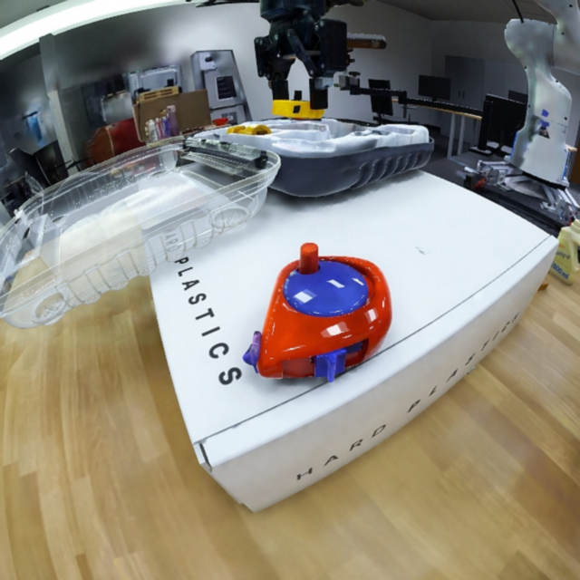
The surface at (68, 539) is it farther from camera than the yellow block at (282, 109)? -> No.
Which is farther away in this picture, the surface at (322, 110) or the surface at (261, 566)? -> The surface at (322, 110).
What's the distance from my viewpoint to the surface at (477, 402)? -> 20.6 cm.
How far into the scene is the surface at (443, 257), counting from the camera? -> 17.7 cm.
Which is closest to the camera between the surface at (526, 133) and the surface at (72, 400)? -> The surface at (72, 400).
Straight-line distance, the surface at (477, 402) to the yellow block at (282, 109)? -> 35.9 cm.
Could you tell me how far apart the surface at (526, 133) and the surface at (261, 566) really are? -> 85.3 cm.
